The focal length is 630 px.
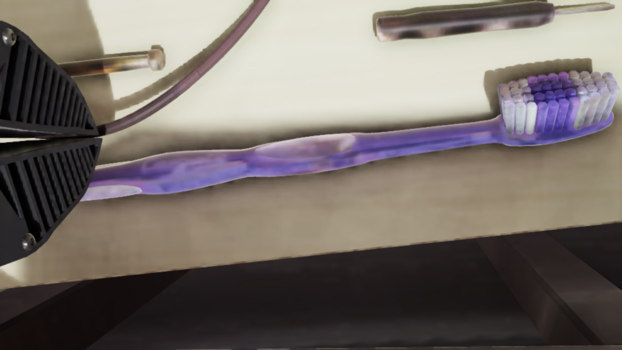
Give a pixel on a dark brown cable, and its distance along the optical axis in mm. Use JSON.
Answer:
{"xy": [262, 3], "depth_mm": 191}

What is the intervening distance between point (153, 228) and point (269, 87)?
0.061 m

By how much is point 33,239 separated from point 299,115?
88mm

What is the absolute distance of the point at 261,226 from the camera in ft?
0.666

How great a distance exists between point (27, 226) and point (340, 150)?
0.285 ft

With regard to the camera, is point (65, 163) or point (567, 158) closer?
point (65, 163)

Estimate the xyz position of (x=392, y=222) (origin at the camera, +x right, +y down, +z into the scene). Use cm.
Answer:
(2.6, 1.5, 19.7)

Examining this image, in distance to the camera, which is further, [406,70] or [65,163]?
[406,70]

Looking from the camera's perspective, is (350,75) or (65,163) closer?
(65,163)

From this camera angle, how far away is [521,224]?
0.192m

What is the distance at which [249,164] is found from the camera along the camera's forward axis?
0.624 feet

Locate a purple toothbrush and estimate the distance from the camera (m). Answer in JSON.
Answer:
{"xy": [568, 115], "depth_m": 0.173}

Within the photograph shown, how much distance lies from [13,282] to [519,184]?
0.172 metres

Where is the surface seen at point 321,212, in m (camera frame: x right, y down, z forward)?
(0.003, 0.012, 0.200)

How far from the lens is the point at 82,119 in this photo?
172 millimetres

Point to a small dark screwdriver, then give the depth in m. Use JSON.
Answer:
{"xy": [427, 28], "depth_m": 0.183}

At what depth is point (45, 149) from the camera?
0.150m

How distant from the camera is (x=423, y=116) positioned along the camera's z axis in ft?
0.634

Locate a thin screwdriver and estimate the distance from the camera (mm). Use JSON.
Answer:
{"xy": [157, 62], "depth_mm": 195}

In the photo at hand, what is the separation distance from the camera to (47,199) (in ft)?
0.502

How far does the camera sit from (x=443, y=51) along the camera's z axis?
19.1cm
